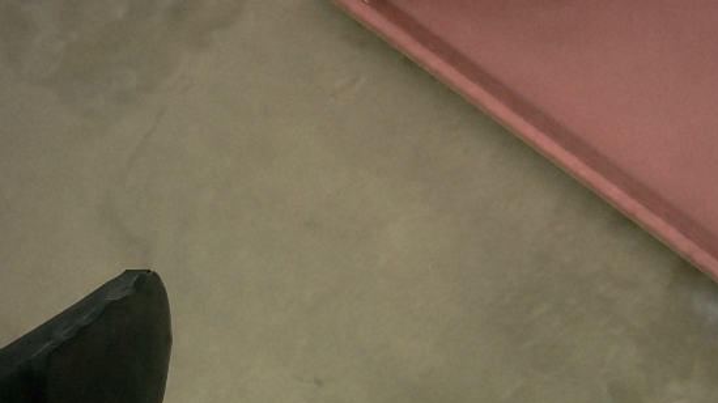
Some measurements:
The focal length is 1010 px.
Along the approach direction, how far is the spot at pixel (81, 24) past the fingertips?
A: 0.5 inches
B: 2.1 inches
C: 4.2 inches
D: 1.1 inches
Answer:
C
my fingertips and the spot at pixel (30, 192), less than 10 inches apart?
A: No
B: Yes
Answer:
B
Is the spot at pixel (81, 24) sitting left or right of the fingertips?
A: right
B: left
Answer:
B
